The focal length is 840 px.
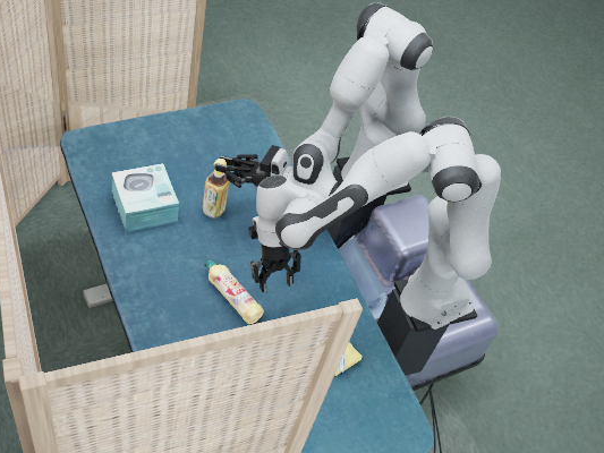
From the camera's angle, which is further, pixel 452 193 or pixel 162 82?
pixel 162 82

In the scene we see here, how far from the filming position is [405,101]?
94.17 inches

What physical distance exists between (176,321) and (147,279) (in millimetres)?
158

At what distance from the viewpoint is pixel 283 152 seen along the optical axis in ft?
7.584

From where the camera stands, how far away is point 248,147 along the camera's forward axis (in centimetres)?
275.6

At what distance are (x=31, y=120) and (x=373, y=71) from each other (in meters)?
1.412

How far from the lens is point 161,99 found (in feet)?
10.858

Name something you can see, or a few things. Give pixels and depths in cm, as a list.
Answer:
- yellow bottle [219, 279]: 236.0 cm

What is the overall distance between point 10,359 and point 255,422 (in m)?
0.516

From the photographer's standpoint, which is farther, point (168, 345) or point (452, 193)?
point (452, 193)

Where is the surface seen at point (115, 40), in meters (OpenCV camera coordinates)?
(-0.663, -0.662, 2.981)

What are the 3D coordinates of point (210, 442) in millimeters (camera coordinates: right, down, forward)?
(-162, 380, 1477)

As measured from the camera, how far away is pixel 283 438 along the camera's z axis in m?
1.603

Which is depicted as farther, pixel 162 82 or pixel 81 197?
pixel 162 82

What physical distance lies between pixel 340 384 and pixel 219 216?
2.104 feet

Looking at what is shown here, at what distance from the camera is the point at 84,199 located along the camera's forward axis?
251.2cm

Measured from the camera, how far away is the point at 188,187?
261.0 centimetres

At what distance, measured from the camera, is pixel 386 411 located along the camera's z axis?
2257 millimetres
